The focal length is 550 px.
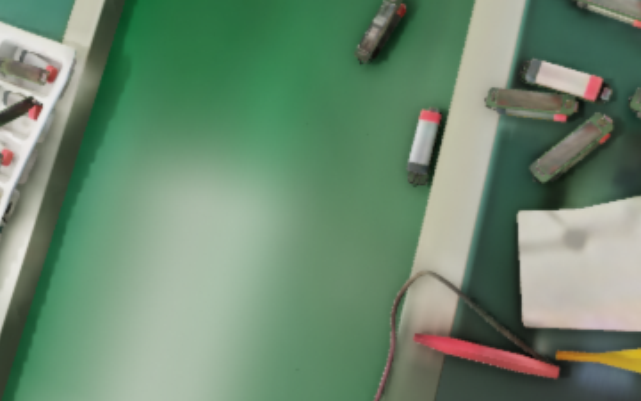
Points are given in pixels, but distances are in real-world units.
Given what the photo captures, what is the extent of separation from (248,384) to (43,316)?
0.257 metres

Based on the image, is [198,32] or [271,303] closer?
[271,303]

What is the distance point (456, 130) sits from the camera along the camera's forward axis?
1.460 ft

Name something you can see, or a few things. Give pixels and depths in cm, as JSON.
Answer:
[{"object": "battery module", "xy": [531, 100], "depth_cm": 41.1}]

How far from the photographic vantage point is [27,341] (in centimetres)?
63.8

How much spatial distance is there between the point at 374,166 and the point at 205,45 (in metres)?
0.237

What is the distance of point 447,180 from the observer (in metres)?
0.443

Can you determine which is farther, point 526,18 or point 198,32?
point 198,32

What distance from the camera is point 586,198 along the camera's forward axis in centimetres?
39.8

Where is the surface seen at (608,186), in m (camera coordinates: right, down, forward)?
(0.215, -0.010, 0.392)

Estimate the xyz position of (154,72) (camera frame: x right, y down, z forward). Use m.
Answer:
(-0.178, -0.140, 0.619)

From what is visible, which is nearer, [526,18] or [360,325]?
[526,18]

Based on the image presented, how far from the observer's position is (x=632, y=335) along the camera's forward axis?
1.229ft

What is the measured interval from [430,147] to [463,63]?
0.249 feet

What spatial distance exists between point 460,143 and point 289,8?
0.238 metres

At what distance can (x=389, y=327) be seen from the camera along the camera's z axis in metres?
0.475

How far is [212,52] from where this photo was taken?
590 mm

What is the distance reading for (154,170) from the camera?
1.970 ft
